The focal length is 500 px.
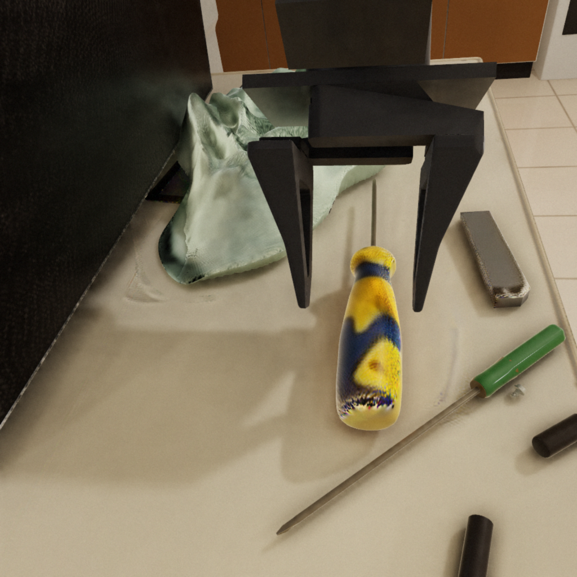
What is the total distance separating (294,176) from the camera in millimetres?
214

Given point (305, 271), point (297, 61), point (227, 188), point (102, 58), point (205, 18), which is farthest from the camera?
point (205, 18)

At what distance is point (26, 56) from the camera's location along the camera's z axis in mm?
241

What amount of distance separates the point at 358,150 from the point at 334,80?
0.050 m

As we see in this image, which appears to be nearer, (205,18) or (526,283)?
(526,283)

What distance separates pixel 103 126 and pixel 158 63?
100 mm

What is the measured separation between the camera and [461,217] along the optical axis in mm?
332

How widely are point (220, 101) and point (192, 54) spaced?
0.060 meters

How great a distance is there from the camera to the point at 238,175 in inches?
13.60

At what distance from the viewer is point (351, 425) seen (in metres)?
0.226

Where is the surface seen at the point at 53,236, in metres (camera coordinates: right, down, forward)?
(-0.123, -0.027, 0.265)

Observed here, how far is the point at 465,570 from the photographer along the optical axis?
18.1 cm

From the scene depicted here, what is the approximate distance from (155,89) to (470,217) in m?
0.245

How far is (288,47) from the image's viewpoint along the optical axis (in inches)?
5.99

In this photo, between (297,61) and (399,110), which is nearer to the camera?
(297,61)

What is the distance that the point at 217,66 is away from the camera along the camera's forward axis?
0.816 m

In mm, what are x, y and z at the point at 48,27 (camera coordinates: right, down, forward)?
(-122, -133, 257)
